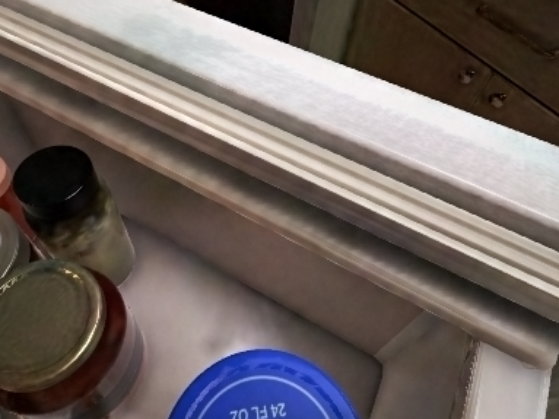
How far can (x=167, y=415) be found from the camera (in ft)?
0.907

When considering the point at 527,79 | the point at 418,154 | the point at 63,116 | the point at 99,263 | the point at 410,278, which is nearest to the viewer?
the point at 418,154

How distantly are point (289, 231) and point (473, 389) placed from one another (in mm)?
89

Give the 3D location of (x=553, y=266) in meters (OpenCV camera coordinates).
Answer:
(0.093, 0.018, 0.150)

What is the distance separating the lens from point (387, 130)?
0.159 meters

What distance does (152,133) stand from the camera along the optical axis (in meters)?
0.199

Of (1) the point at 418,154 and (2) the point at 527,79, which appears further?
(2) the point at 527,79

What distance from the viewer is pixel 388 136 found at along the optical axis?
0.157 metres

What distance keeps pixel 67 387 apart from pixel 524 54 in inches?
35.07

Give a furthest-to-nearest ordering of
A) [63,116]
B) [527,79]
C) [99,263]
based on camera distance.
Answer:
[527,79] > [99,263] > [63,116]

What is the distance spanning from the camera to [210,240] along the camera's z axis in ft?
0.965

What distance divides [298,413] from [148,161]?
12.5 centimetres

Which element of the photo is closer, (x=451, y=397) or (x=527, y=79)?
(x=451, y=397)

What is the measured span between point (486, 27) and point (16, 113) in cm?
85.1

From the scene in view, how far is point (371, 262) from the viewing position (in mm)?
178

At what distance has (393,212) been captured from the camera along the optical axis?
151 millimetres

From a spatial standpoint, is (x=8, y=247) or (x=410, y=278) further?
(x=8, y=247)

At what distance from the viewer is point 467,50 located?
876 mm

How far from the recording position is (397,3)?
96.3 centimetres

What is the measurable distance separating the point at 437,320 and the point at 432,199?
9.3cm

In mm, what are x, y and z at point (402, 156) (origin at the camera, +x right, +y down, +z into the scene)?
(44, -20, 153)

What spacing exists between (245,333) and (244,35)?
0.208m

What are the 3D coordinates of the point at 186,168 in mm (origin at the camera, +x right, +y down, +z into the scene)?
(-44, -20, 192)
